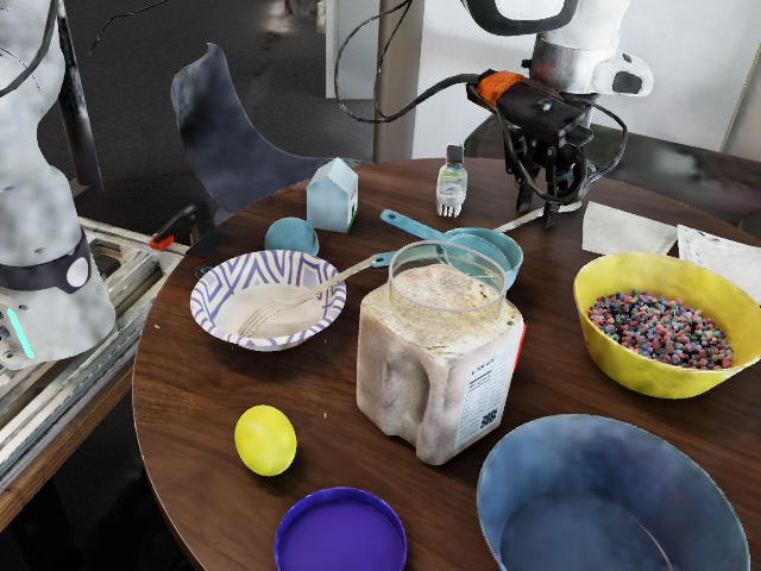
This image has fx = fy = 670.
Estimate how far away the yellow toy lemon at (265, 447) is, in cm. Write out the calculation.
Physical span ≈ 5.3 cm
Opposite edges: (265, 405), (265, 475)
Span in pixels = 475 - 405 = 70 px
Depth = focal length * physical span / span in pixels = 670 * 5.3 / 70 = 50.7 cm
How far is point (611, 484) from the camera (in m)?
0.520
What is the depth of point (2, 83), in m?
0.670
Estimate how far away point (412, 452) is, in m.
0.557
